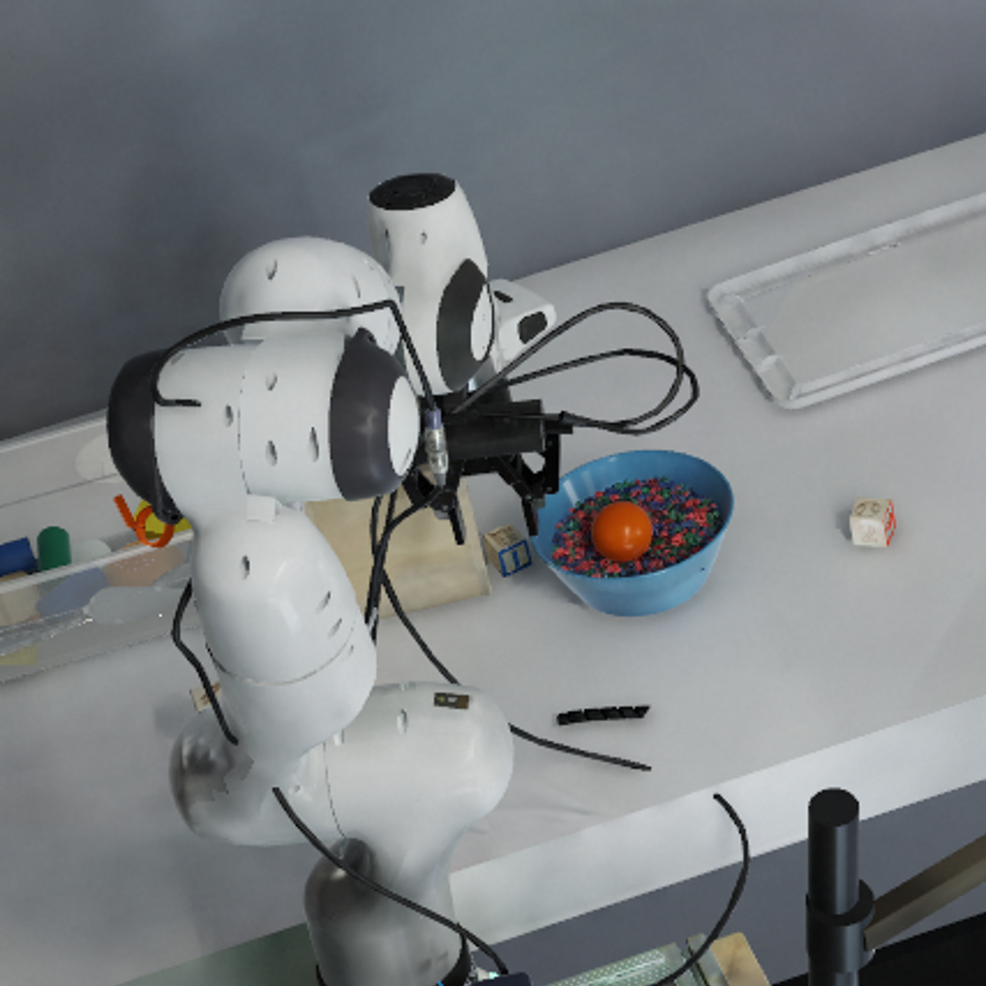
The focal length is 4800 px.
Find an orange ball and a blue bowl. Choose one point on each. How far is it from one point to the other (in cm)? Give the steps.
Orange ball: pixel (626, 541), depth ~ 401.9 cm
Blue bowl: pixel (620, 594), depth ~ 400.4 cm
Gap across the image ~ 4.5 cm
Depth gap = 401.9 - 400.4 = 1.5 cm
Distance = sqrt(gap across the image**2 + depth gap**2) = sqrt(4.5**2 + 1.5**2) = 4.7 cm
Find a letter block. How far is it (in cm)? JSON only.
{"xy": [509, 541], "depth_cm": 410.4}
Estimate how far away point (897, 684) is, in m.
3.927
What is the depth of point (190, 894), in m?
3.854
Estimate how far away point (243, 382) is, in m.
3.291
